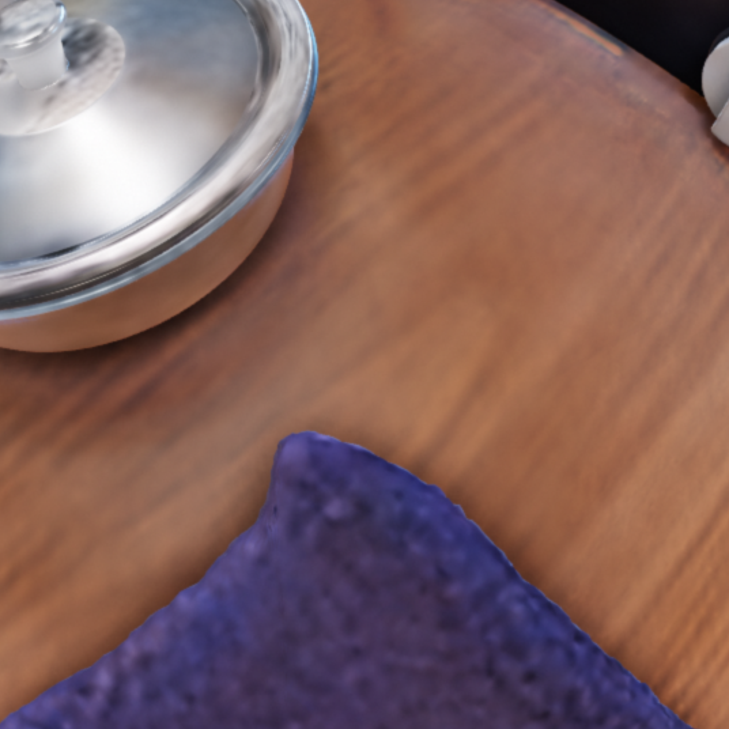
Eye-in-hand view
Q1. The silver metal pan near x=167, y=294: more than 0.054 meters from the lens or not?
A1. yep

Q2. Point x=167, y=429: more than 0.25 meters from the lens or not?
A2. nope

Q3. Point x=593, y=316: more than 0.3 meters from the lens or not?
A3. nope

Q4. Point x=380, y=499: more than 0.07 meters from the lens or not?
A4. yep

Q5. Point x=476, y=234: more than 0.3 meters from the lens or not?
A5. nope

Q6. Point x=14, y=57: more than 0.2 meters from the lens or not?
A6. nope

